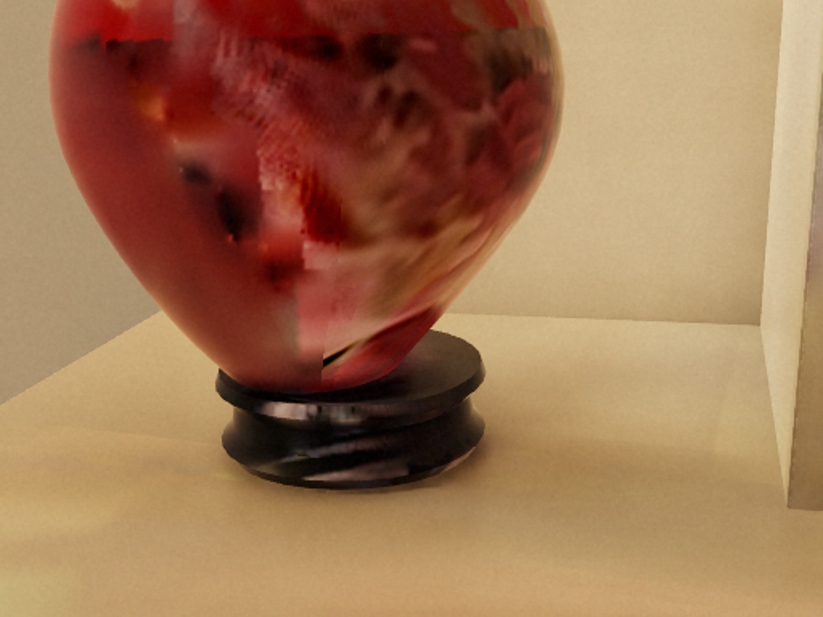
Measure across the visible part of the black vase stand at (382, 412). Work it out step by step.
True size ~ 12.3 cm
Endpoints: (222, 442), (470, 397)
Apparent size = sqrt((470 - 222)**2 + (442 - 397)**2) = 252 px
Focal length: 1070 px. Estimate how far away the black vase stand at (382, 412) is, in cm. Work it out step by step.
Distance = focal length * true size / apparent size = 1070 * 12.3 / 252 = 52.2 cm
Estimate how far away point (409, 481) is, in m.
0.489
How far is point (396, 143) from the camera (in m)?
0.396
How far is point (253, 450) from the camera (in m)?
0.500
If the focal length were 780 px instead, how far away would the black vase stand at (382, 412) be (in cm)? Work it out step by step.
Distance = focal length * true size / apparent size = 780 * 12.3 / 252 = 38.1 cm
